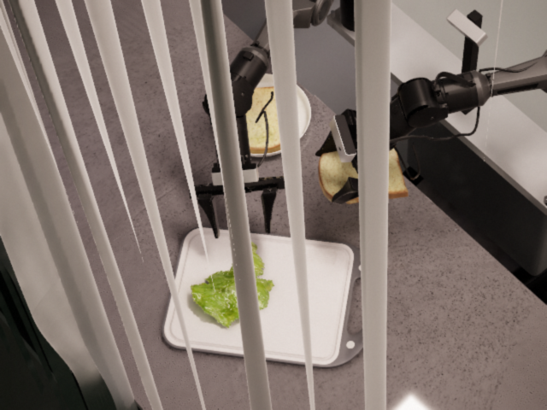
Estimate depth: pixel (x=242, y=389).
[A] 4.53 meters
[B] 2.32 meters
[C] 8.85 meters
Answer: B
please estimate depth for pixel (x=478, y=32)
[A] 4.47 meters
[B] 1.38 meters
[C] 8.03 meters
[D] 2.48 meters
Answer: D
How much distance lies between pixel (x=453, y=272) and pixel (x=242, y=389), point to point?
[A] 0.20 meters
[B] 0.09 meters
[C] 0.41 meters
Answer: C
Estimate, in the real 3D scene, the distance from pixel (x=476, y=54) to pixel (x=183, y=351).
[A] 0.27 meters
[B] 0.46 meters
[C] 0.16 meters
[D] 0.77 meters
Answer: D
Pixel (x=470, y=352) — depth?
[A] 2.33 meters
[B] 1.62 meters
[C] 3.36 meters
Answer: A
